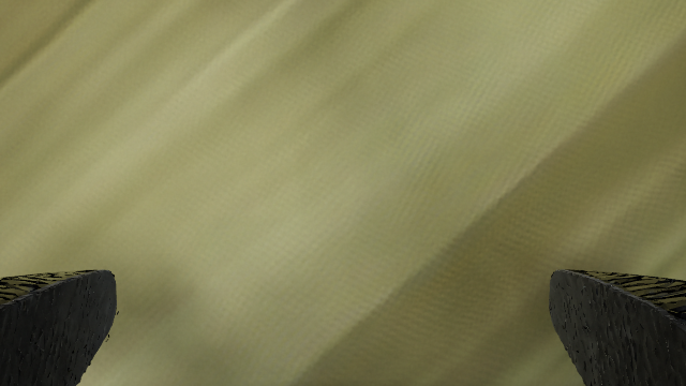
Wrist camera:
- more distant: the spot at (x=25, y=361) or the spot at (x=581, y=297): spot at (x=581, y=297)
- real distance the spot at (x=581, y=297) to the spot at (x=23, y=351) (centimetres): 10
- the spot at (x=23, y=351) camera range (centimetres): 11
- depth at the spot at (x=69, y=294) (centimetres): 13
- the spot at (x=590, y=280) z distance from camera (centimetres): 13
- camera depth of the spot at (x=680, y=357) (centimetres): 10
